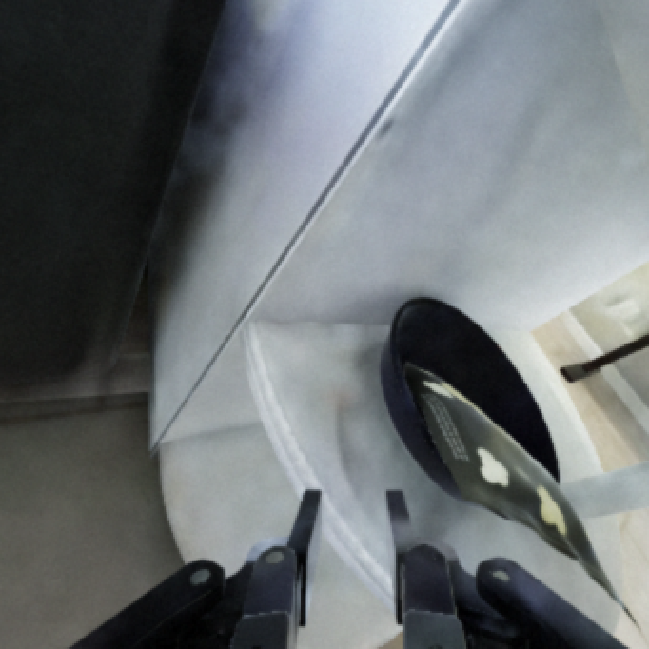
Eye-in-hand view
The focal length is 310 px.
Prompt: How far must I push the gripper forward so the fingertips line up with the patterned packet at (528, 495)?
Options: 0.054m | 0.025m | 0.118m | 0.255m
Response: 0.025m

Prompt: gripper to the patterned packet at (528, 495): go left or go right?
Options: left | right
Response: right

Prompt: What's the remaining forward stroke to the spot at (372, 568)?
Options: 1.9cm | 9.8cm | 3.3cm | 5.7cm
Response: 5.7cm

